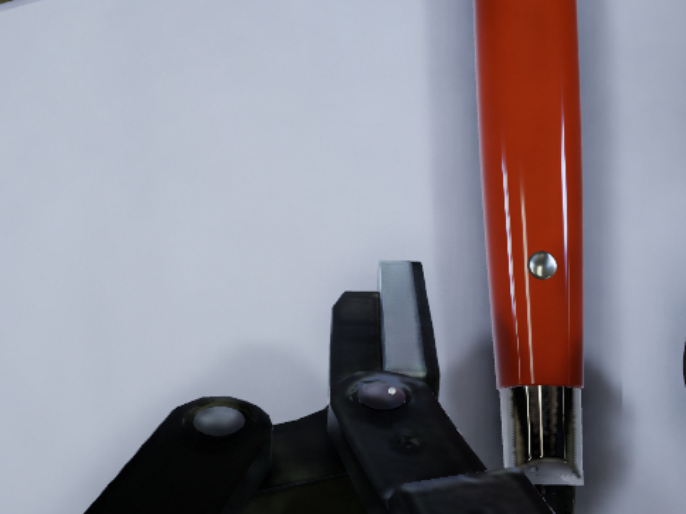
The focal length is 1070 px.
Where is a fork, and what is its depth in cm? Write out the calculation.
Location: (539, 215)
Edge pixels: (484, 227), (583, 223)
Apparent size = sqrt((583 - 484)^2 + (227 - 223)^2) = 99 px
Actual size: about 1.6 cm
Depth = focal length * actual size / apparent size = 1070 * 1.6 / 99 = 17.3 cm
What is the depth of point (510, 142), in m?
0.180
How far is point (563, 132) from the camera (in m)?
0.180
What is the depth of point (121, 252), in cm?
18.7
